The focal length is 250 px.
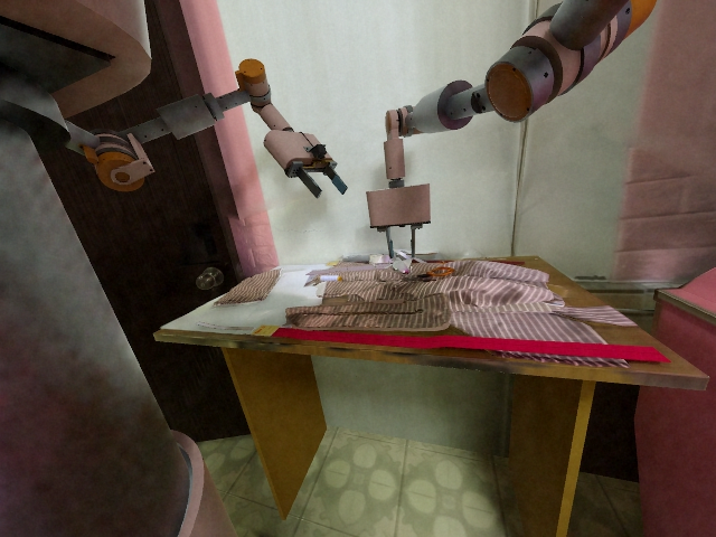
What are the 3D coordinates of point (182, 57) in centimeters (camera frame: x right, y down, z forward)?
(-50.2, -60.4, 71.1)

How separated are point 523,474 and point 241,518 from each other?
2.955ft

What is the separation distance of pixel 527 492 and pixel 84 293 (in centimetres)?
99.3

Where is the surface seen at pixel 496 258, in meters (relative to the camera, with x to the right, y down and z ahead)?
(0.369, -0.025, 0.662)

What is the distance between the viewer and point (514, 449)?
2.586 ft

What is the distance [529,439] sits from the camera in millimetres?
633

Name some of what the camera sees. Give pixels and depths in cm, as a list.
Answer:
- white paper pattern sheets (201,313): 56.8 cm
- brown striped fabric strip (401,314): 44.2 cm
- large striped fabric panel (492,305): 40.1 cm
- long red strip (377,339): 38.3 cm
- large white sheet (281,293): 62.2 cm

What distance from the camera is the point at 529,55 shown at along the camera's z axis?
21.9 centimetres

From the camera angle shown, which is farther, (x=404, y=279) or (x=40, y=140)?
(x=404, y=279)

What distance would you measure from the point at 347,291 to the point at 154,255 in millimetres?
743

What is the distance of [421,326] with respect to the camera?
39.9 centimetres

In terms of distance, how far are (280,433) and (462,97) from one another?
0.96 metres

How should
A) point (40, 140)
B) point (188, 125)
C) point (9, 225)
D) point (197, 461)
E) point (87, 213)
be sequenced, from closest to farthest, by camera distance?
1. point (9, 225)
2. point (40, 140)
3. point (197, 461)
4. point (188, 125)
5. point (87, 213)

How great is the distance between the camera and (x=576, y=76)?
23.1cm

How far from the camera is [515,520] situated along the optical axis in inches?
28.84

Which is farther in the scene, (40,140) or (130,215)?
(130,215)

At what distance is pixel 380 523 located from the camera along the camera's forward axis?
769 mm

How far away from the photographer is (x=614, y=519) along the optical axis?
0.71m
